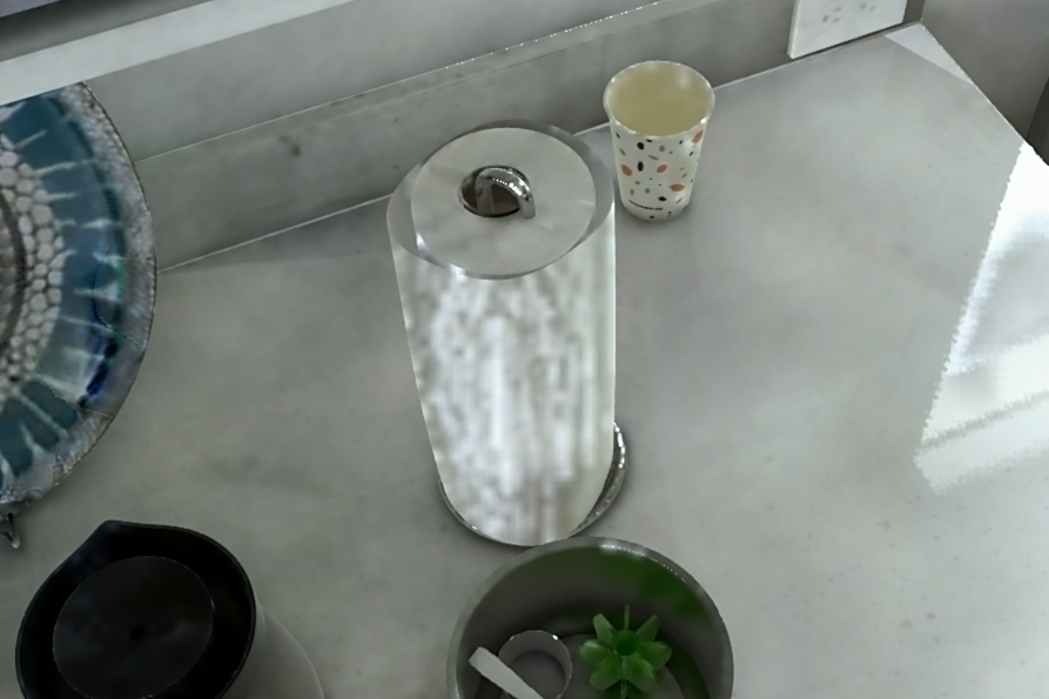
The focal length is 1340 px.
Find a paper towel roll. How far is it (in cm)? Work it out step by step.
Pixel: (519, 369)
Endpoints: (407, 334), (615, 330)
Size in the image = sqrt((615 - 407)**2 + (334 - 330)**2) = 208 px
Real size ~ 12.9 cm
Distance = focal length * real size / size in the image = 1340 * 12.9 / 208 = 83.1 cm
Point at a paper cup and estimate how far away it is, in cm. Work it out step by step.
Pixel: (663, 160)
Endpoints: (659, 61), (659, 220)
Size in the image = 220 - 61 = 159 px
Real size ~ 13.1 cm
Distance = focal length * real size / size in the image = 1340 * 13.1 / 159 = 110.4 cm
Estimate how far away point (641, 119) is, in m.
1.122
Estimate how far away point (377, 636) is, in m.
0.927
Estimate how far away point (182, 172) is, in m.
1.043
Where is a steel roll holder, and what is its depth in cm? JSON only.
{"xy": [526, 195], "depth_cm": 74.4}
